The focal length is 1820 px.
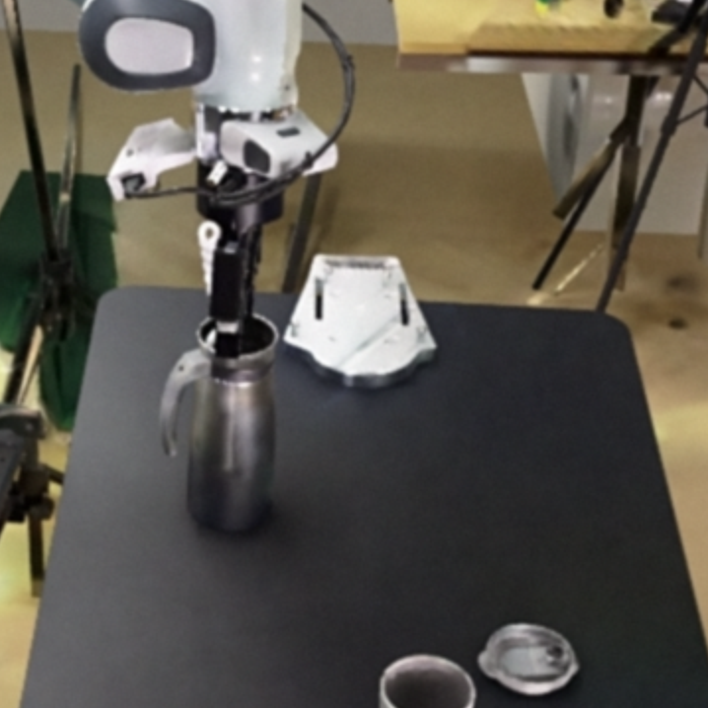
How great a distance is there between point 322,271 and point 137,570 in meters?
0.62

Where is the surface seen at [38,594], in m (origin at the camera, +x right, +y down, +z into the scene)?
(-0.368, 0.281, 2.106)

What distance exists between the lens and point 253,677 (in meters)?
1.80

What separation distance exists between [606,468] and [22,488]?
67.2 centimetres

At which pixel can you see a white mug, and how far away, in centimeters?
(423,695), 168.5 centimeters

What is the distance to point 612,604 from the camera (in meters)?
1.93

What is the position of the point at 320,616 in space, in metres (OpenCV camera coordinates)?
(-0.035, 0.271, 1.882)

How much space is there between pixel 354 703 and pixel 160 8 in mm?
729

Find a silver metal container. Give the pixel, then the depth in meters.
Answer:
(225, 503), 1.955 meters

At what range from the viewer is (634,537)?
6.655ft

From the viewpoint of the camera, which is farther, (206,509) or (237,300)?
(206,509)

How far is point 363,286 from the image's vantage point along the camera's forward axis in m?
2.38

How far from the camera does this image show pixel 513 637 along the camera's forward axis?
1.87 metres

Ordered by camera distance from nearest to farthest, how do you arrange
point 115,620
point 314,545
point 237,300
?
point 237,300 → point 115,620 → point 314,545

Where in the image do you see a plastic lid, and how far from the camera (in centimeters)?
[547,653], 184.4 centimeters

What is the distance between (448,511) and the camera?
2.04m

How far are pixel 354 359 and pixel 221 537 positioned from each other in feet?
1.17

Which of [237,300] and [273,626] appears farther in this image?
[273,626]

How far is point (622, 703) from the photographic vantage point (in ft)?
5.95

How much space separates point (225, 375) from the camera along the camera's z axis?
187.1cm

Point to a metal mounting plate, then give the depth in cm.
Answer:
[359,348], 226.0 cm
